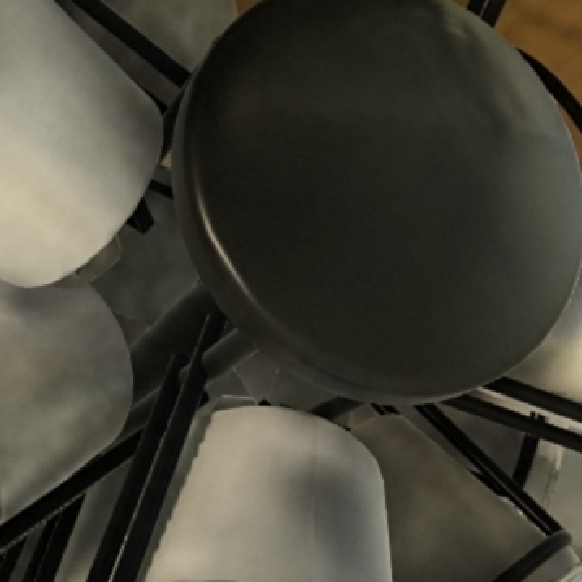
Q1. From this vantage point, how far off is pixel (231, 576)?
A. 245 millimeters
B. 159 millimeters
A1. B

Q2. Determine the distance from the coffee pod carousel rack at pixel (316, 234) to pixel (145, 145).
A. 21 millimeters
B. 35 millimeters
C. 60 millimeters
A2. B

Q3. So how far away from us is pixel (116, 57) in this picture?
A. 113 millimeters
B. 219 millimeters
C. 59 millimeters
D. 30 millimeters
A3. B

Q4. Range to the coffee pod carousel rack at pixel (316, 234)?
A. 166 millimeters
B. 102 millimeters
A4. A

